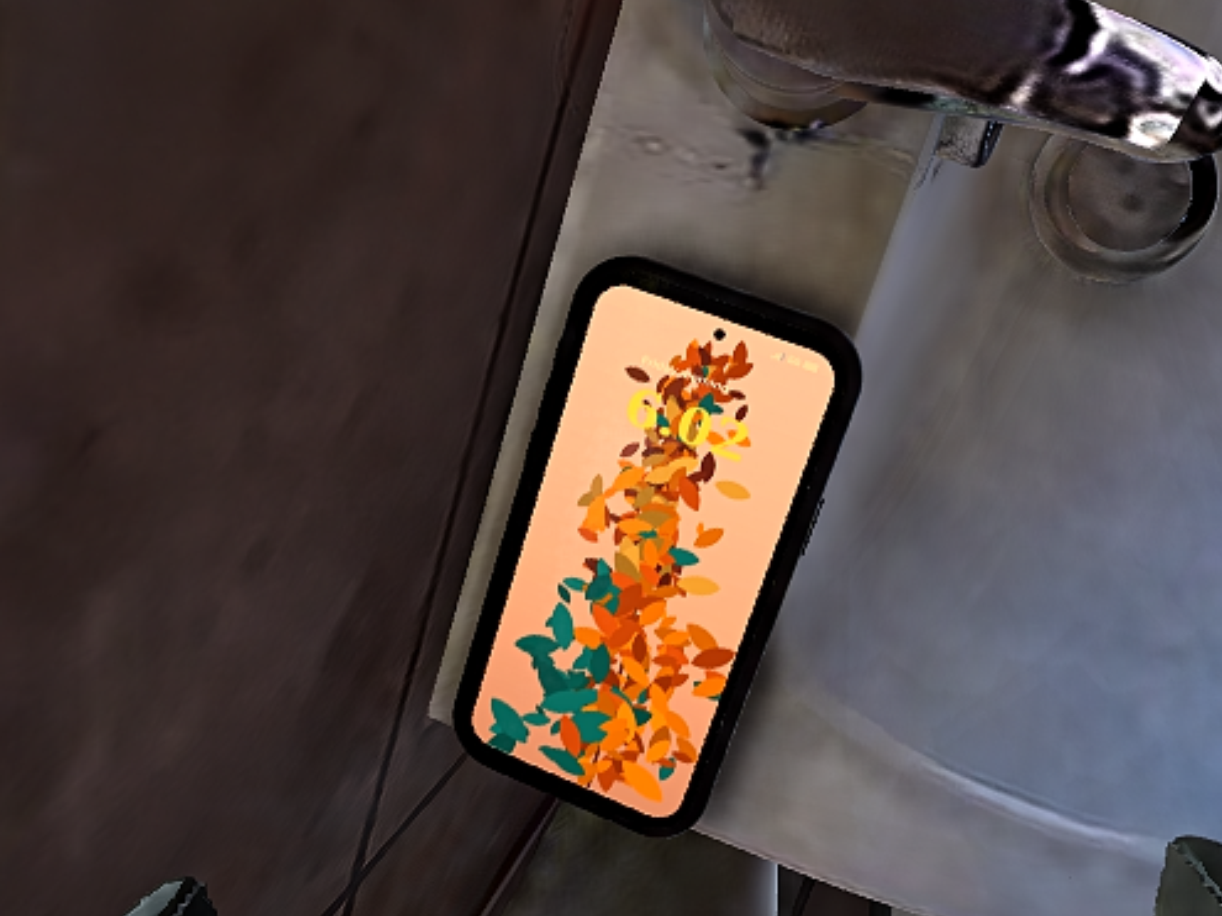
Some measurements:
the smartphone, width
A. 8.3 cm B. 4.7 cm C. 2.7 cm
A.
